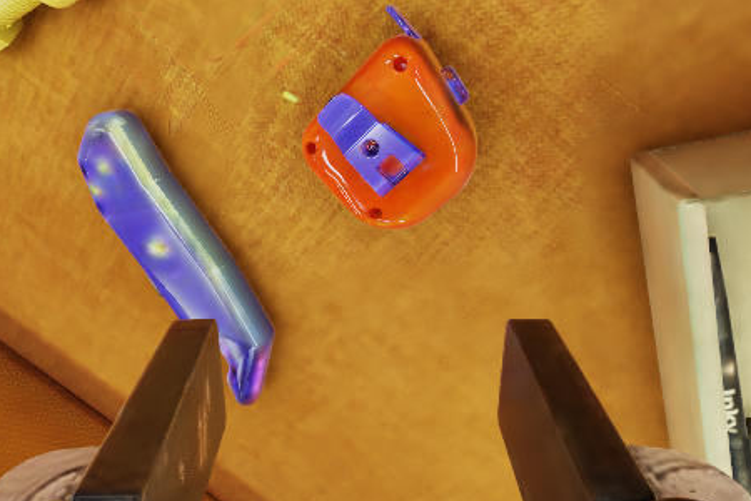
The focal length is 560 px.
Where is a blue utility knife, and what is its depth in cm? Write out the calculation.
Pixel: (186, 271)
Edges: (88, 120), (265, 380)
Size in pixels = √((265 − 88)² + (380 − 120)²) = 315 px
True size ≈ 13.2 cm
Depth = focal length × true size / size in pixels = 560 × 13.2 / 315 = 23.5 cm
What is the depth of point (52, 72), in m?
0.23
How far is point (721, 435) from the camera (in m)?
0.17
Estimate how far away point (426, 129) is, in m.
0.17
